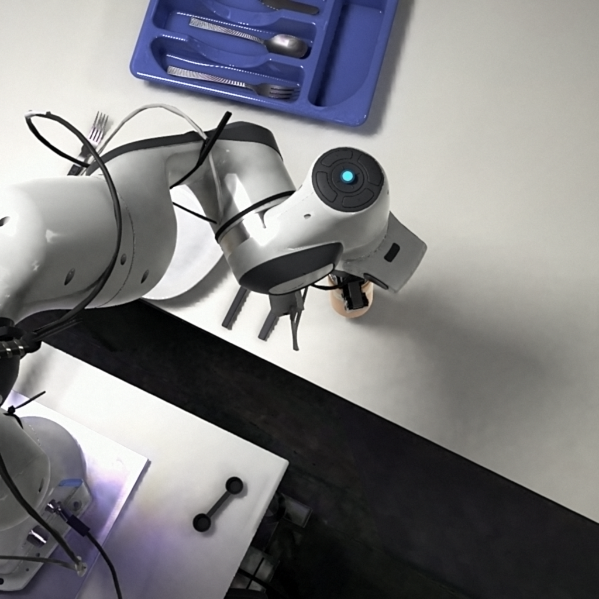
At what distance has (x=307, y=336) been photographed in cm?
158.1

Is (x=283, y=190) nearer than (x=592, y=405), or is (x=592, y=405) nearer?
(x=283, y=190)

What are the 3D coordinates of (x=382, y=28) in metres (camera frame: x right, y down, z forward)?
(0.117, -0.383, 1.636)

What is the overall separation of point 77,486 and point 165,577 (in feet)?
0.535

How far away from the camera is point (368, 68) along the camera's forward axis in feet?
5.482

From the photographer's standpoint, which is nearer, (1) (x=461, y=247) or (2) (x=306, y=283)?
(2) (x=306, y=283)

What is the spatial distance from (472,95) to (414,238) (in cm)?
48.2

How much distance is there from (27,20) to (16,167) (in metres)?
0.232

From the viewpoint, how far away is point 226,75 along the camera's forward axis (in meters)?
1.680

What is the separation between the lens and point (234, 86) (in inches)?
65.94

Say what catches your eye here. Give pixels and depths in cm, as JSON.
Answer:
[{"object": "spoon", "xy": [286, 43], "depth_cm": 168.4}, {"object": "ribbed fork", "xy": [261, 89], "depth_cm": 166.6}]

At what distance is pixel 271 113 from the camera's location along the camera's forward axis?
5.457 ft

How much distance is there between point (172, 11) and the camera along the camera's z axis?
1707 mm

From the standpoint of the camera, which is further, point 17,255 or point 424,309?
point 424,309

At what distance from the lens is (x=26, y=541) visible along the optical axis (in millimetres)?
1444

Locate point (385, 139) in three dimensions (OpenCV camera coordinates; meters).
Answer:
(0.123, -0.228, 1.644)

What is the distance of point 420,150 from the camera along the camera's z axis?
163.8cm

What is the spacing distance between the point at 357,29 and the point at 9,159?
1.771 feet
